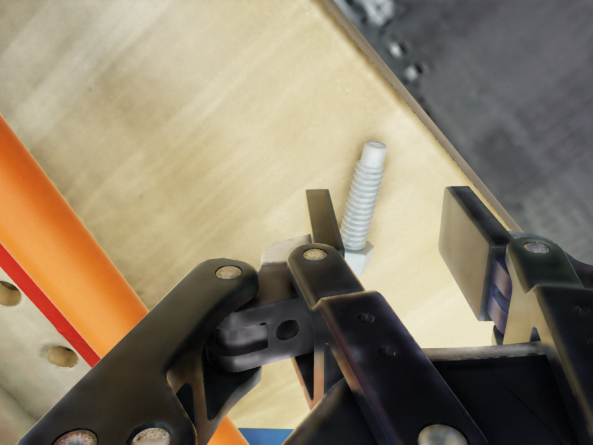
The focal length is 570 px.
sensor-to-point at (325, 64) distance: 19.7cm.
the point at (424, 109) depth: 101.5cm.
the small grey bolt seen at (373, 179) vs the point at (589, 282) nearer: The point at (589, 282).
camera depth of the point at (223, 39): 19.1cm.
